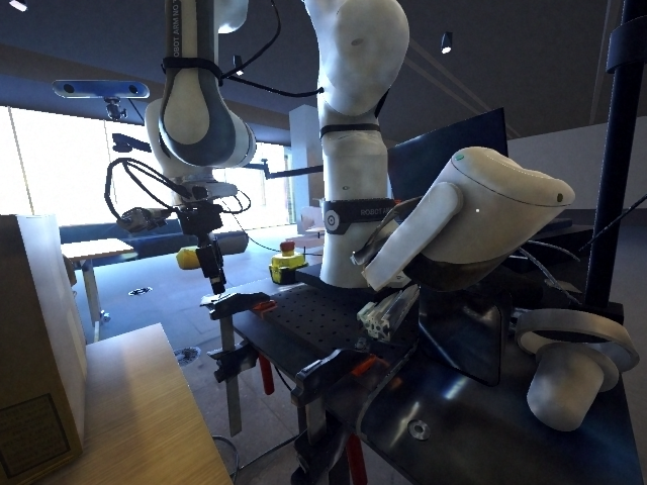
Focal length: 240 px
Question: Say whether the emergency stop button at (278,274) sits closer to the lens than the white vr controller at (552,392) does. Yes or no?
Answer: No.

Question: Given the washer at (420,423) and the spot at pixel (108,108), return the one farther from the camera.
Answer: The spot at pixel (108,108).

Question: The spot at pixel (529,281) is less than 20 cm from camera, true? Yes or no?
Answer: No.

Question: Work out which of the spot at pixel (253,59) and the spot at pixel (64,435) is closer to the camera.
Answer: The spot at pixel (64,435).

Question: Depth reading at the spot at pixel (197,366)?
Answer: Approximately 152.5 cm.

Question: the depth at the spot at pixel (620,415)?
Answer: Approximately 20.8 cm.

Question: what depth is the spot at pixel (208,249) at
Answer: Approximately 41.9 cm.

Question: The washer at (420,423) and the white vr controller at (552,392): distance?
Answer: Approximately 10.9 cm.

